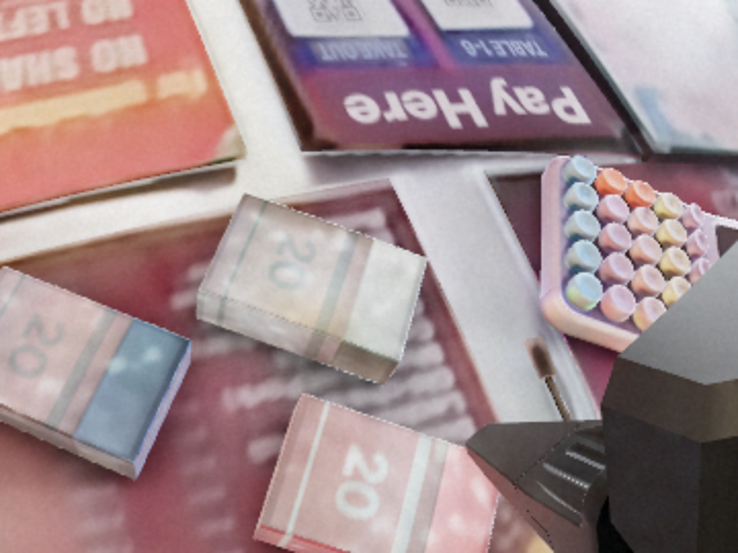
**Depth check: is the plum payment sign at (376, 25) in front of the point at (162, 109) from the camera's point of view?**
no

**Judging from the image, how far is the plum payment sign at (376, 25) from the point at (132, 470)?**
approx. 307 millimeters

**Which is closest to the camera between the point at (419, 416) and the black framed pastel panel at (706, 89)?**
the point at (419, 416)

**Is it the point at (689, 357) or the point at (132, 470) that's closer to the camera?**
the point at (689, 357)

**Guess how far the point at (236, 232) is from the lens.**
approx. 295 millimeters

